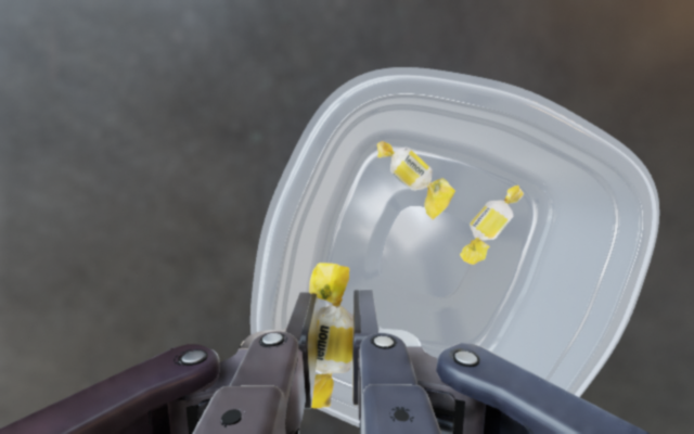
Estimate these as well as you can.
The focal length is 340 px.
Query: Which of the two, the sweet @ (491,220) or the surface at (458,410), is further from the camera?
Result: The sweet @ (491,220).
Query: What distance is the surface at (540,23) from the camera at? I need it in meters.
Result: 0.185 m.
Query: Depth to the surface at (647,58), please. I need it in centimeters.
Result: 18.9 cm.
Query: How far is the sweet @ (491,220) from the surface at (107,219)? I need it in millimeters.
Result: 226 mm.
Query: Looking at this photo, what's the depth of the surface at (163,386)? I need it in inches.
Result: 2.7 in.
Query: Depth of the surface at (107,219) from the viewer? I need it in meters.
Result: 0.202 m.
